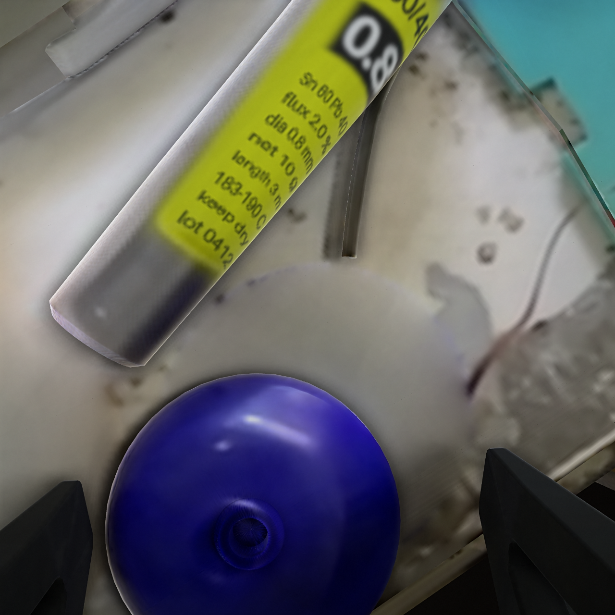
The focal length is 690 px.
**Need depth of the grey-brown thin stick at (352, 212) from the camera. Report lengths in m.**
0.117 m

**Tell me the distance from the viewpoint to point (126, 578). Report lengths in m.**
0.110 m

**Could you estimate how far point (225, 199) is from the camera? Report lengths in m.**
0.103 m

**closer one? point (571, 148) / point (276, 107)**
point (276, 107)

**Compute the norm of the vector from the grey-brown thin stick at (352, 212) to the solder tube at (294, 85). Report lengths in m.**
0.025 m

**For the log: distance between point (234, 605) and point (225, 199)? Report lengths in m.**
0.062 m

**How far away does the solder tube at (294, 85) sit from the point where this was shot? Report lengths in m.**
0.101 m

